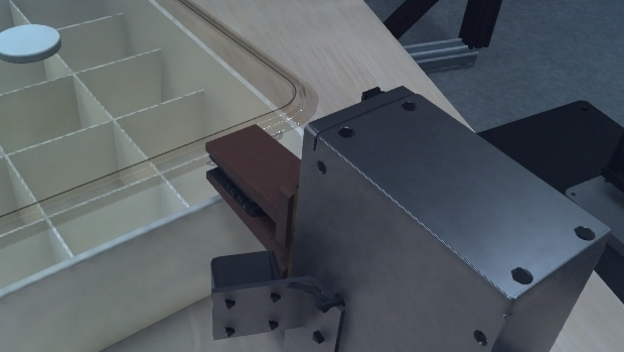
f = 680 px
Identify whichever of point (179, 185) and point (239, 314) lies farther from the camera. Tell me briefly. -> Point (179, 185).
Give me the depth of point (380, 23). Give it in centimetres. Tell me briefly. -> About 62.8 cm.
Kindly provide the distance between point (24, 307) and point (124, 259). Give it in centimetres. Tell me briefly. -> Close to 4.6 cm.
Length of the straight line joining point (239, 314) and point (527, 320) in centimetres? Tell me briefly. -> Straight line: 10.3 cm.
